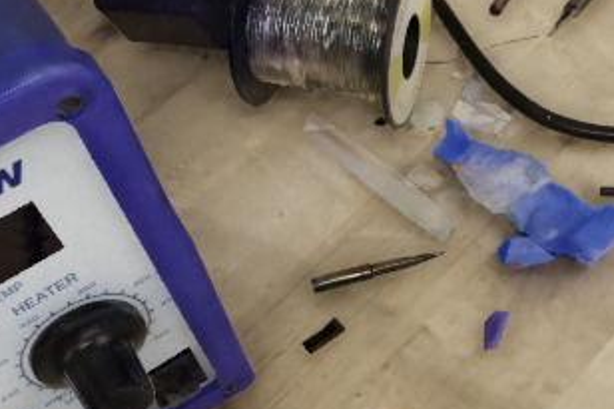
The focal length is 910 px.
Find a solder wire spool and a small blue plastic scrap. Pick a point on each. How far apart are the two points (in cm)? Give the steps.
Solder wire spool: pixel (294, 24), depth: about 29.9 cm
Small blue plastic scrap: pixel (535, 194), depth: about 29.4 cm
Gap in the image plane: about 9.6 cm
Depth gap = 29.9 - 29.4 = 0.5 cm
Distance = sqrt(gap in the image plane^2 + depth gap^2) = sqrt(9.6^2 + 0.5^2) = 9.6 cm
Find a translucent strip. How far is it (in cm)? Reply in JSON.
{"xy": [371, 170], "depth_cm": 31.3}
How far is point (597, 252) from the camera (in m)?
0.278
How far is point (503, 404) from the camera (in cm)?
26.7
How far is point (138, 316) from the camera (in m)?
0.216
